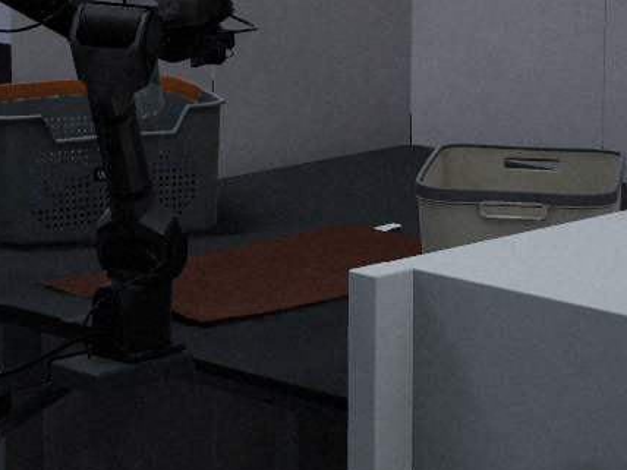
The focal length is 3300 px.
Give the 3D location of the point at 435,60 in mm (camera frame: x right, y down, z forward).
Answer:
(203, -290, 5491)

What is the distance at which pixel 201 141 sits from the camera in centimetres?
476.8

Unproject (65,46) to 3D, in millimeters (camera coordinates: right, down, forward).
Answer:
(-378, -288, 5024)

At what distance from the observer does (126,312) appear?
3912 millimetres

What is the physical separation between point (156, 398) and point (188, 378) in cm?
118.2

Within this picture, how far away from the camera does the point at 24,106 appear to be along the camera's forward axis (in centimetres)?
491.5

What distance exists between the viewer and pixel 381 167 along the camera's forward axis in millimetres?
5314

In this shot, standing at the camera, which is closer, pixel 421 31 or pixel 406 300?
pixel 406 300

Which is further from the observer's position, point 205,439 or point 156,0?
point 205,439

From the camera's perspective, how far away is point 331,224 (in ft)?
16.009

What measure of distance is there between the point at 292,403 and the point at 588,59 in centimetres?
145.1

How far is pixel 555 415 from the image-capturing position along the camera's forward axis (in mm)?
3127

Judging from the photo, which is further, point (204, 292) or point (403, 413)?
point (204, 292)

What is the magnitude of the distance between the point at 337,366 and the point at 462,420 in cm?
84.6

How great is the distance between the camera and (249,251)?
4691 millimetres

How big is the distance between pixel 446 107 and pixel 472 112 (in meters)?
0.060

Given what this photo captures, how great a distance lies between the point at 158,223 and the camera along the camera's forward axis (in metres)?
3.903
